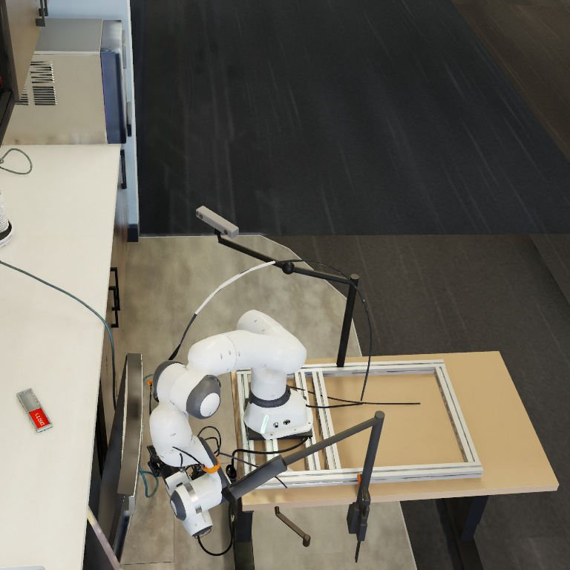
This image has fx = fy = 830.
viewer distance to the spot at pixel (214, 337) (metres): 2.30
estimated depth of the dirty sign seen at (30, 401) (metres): 2.55
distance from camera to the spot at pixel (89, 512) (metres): 2.33
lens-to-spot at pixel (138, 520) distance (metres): 3.25
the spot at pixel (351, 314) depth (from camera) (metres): 2.75
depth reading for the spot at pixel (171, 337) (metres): 4.09
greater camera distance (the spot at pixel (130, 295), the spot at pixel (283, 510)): spot at pixel (130, 295)
